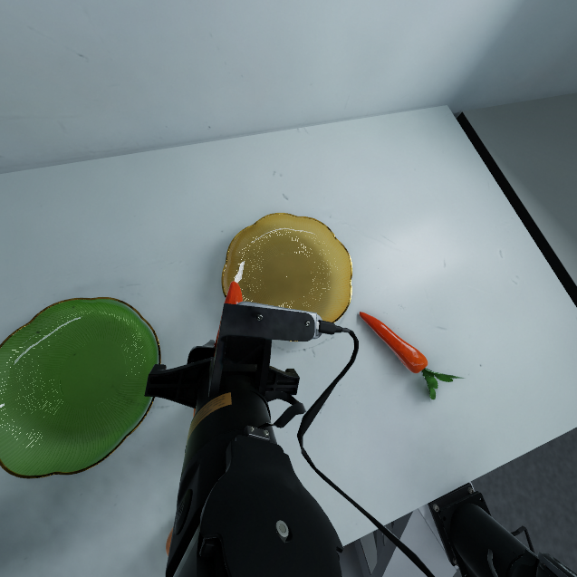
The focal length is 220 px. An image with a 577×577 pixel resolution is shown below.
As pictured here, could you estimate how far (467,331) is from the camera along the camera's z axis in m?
0.459

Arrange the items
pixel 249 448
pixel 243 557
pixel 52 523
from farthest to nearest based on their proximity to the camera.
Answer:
1. pixel 52 523
2. pixel 249 448
3. pixel 243 557

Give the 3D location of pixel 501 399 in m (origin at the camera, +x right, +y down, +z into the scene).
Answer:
(0.402, 0.200, 0.443)

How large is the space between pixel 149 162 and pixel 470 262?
0.764 metres

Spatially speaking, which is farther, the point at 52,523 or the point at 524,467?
the point at 524,467

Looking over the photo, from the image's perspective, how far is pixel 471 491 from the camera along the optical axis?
409 millimetres

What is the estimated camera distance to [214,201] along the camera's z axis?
453mm

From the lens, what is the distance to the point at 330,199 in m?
0.481

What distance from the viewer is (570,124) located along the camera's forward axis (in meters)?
0.608

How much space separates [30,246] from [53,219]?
0.064 meters

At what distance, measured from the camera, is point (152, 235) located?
16.88 inches

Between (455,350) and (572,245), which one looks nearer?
(455,350)

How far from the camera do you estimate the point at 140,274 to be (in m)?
0.415

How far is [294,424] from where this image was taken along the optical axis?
0.401 meters

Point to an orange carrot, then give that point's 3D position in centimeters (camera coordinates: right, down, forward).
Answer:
[397,345], at (19.5, 9.3, 41.0)

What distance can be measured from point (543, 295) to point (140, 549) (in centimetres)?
86.7

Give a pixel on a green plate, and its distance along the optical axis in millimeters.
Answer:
(71, 351), 380 millimeters

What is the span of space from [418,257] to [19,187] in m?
0.858

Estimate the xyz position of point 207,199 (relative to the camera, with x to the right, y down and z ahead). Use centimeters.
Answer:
(-18.1, -20.6, 45.2)
